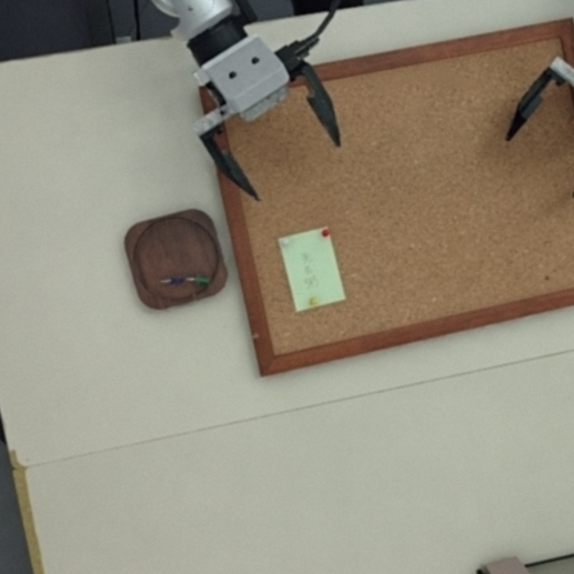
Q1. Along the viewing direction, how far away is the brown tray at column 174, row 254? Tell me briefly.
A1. Around 699 mm.

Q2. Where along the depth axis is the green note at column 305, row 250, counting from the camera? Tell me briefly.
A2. The green note at column 305, row 250 sits about 699 mm away.

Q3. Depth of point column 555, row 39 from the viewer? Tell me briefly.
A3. Looks like 697 mm.

